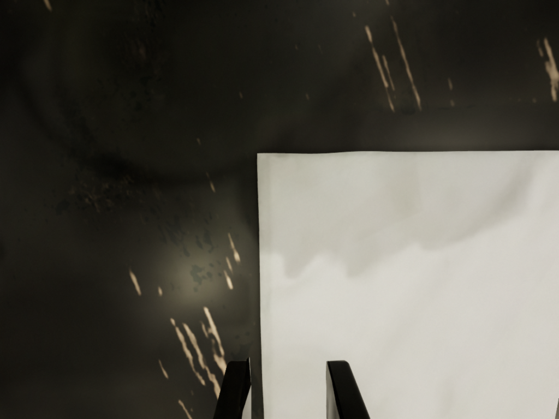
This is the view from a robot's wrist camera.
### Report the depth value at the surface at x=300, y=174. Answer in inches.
Somewhere near 6 inches.

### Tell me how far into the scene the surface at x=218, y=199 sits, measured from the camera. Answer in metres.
Roughly 0.15 metres from the viewpoint.

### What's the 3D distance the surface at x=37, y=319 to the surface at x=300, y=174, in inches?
Close to 6 inches.

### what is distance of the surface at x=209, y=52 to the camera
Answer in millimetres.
The surface at x=209, y=52 sits about 139 millimetres away.

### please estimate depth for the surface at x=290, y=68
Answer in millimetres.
It's about 141 millimetres away.

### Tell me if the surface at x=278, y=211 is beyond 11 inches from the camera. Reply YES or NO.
NO

